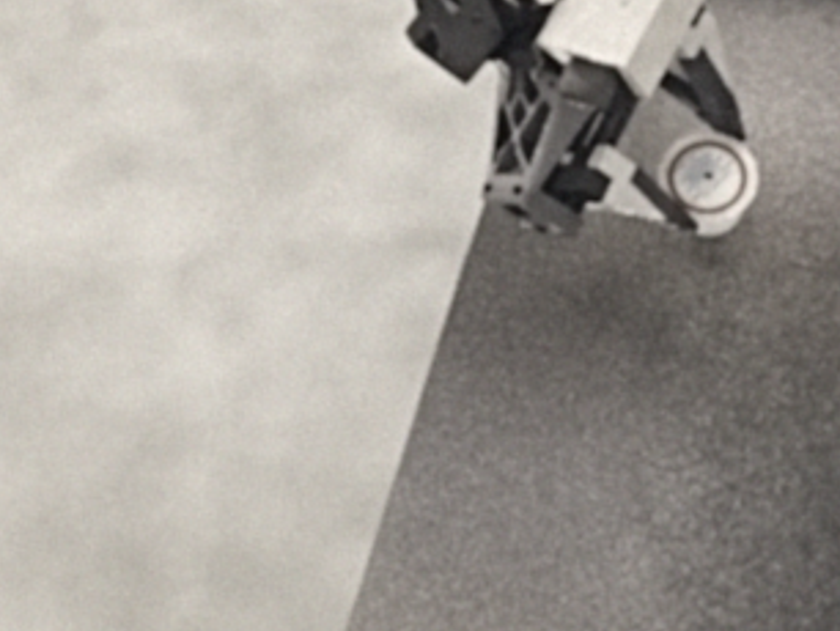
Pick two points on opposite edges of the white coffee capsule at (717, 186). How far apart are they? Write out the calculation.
True size: about 5.1 cm
Endpoints: (680, 140), (740, 213)
Apparent size = sqrt((740 - 680)^2 + (213 - 140)^2) = 94 px
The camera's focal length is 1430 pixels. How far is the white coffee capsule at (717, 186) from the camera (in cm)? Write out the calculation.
Distance = focal length * true size / apparent size = 1430 * 5.1 / 94 = 77.6 cm
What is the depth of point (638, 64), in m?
0.602
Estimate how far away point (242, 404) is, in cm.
168.1
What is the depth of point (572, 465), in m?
0.718
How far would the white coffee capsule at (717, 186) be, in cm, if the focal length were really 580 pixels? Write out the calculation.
Distance = focal length * true size / apparent size = 580 * 5.1 / 94 = 31.5 cm
